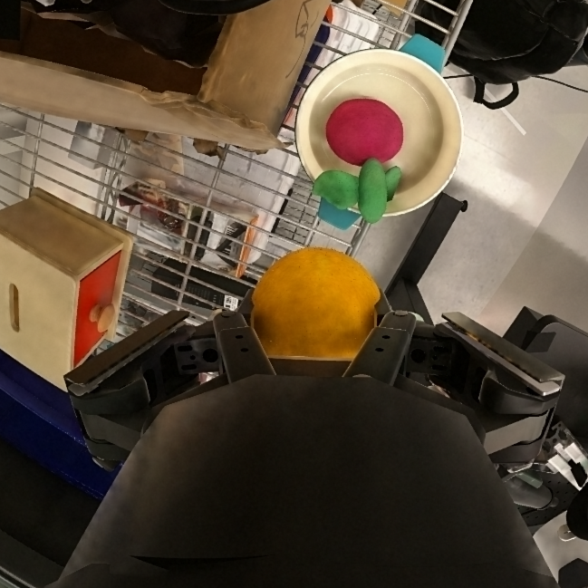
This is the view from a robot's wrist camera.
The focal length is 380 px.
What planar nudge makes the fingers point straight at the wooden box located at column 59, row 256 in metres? left by 0.233, up by 0.002
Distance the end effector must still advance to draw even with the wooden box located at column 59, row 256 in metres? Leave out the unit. 0.099
